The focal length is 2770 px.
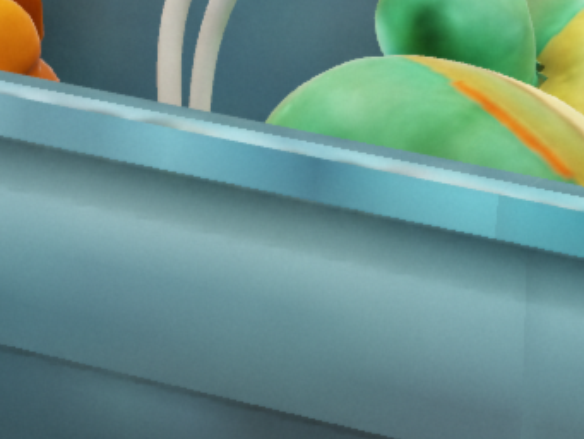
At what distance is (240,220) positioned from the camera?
0.187 metres

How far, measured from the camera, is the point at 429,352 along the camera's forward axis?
0.607ft

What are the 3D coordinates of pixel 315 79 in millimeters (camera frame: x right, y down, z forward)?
(2, -11, 219)

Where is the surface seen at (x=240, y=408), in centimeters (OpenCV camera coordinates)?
(-0.4, 1.3, 19.6)

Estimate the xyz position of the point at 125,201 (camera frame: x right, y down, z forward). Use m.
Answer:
(-0.011, -0.001, 0.191)

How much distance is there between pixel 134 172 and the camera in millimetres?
189

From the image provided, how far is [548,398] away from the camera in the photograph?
0.598ft

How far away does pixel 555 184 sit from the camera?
0.579 feet

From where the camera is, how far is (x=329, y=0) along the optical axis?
0.908 ft

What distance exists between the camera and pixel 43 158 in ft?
0.631

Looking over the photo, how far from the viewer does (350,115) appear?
0.212m

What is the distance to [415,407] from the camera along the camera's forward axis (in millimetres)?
187
